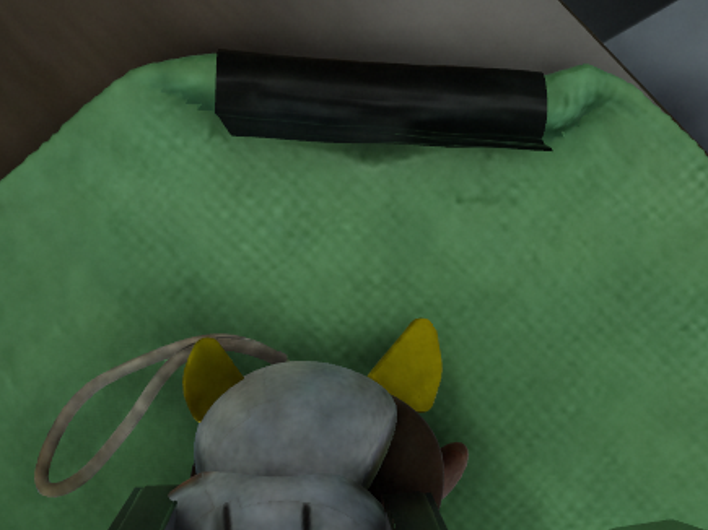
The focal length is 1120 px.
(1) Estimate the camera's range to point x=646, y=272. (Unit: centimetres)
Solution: 17.7 cm.
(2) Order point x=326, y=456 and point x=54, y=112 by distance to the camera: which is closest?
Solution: Point x=326, y=456.
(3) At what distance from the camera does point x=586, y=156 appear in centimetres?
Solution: 17.6 cm.
